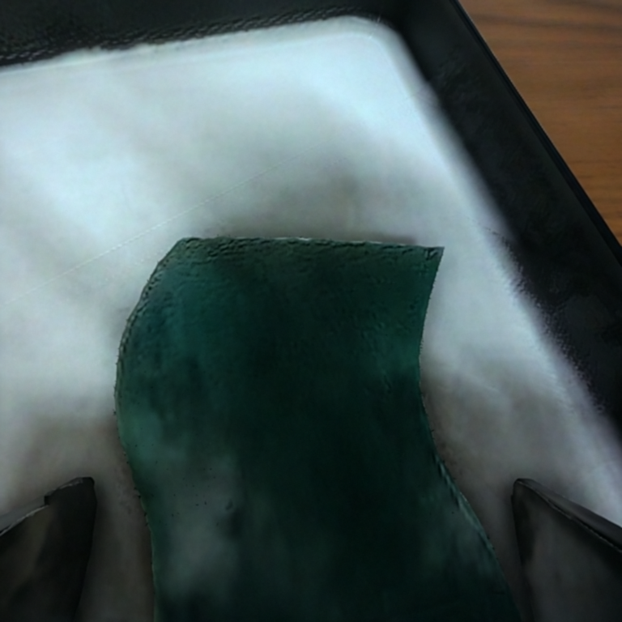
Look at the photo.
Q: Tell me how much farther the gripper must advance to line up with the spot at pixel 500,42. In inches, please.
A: 5.4 in or so.
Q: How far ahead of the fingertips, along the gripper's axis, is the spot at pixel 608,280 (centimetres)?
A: Roughly 1.4 cm ahead of the tips.
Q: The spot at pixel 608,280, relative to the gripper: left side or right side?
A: Going by the photo, right.
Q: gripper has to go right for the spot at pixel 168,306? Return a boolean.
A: False
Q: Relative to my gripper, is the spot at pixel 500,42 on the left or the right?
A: From what I can see, right.
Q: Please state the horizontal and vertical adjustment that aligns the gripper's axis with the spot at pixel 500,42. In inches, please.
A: Shift 3.3 in to the right and 4.8 in up.
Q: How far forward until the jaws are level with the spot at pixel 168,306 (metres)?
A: 0.012 m ahead.
